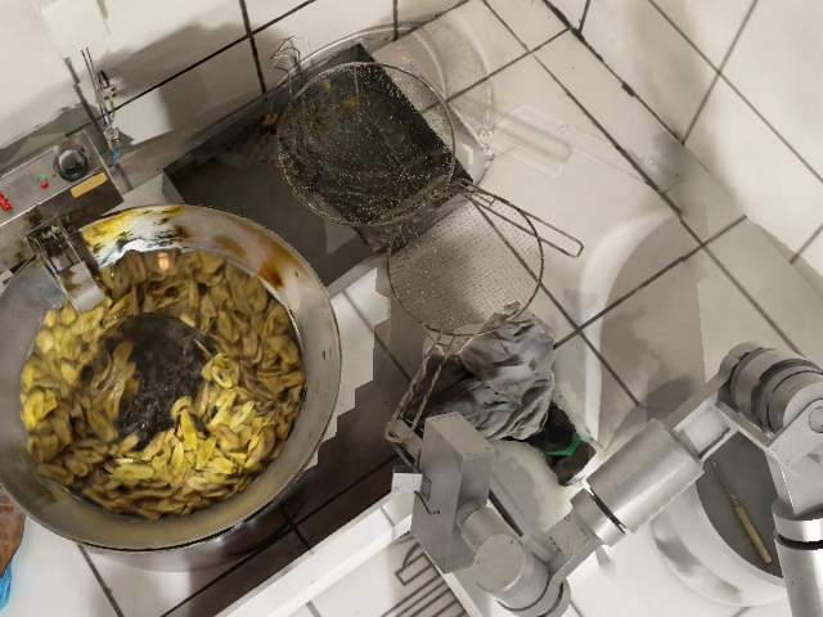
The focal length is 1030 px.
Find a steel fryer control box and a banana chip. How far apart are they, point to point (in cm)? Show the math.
Steel fryer control box: pixel (58, 189), depth ≈ 160.2 cm
Banana chip: pixel (126, 467), depth ≈ 162.7 cm
Difference in the image plane ≈ 44.9 cm
Depth difference = 162.7 - 160.2 = 2.5 cm
Distance = √(difference in the image plane² + depth difference²) = √(44.9² + 2.5²) = 45.0 cm
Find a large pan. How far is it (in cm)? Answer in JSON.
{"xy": [310, 427], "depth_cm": 163.9}
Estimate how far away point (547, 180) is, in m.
2.027
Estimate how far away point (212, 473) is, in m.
1.629
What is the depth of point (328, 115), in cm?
206.9
